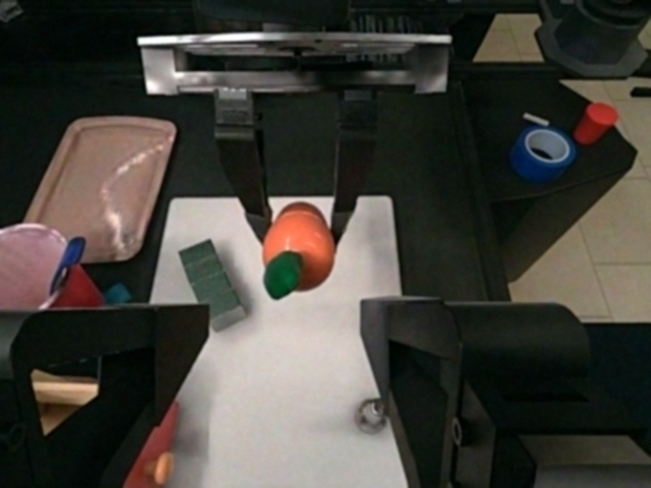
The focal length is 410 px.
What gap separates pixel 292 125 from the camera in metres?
0.581

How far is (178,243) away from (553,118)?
0.802 meters

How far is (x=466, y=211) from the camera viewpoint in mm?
510

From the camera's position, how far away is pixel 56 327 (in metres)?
0.070

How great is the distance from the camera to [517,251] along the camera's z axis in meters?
1.017

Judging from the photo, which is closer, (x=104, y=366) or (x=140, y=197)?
(x=104, y=366)

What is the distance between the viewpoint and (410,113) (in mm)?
592

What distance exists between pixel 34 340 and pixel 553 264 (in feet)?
4.849

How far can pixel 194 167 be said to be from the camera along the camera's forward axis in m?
0.545

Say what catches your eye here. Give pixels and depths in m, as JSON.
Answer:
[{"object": "red cylinder", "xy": [595, 118], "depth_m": 0.772}, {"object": "tape roll", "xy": [557, 149], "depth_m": 0.790}, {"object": "pinkish tan tray", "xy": [89, 168], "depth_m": 0.540}, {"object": "green sliced block", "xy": [225, 310], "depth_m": 0.399}, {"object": "orange carrot", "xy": [307, 243], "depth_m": 0.203}, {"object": "shiny metal knob", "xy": [365, 418], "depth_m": 0.367}]

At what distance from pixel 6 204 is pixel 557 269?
1401mm

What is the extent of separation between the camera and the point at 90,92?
2.014ft

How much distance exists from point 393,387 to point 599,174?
0.872 meters

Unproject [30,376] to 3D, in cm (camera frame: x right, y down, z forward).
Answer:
(-4.7, 2.1, 6.5)

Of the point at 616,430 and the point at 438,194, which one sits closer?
the point at 616,430

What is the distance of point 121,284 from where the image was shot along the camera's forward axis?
46.3 cm

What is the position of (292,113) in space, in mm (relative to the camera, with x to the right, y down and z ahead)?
(-48, -190, 592)

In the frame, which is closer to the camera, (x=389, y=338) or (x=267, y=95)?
(x=389, y=338)
